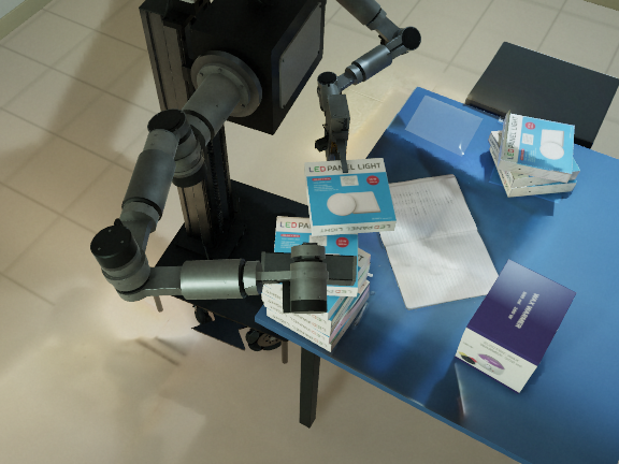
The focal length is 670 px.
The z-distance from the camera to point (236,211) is 2.27 meters.
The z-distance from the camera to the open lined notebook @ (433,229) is 1.74 meters.
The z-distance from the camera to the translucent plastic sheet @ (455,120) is 1.94 meters.
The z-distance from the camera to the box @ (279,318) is 1.55 meters.
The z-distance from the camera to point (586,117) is 1.97 meters.
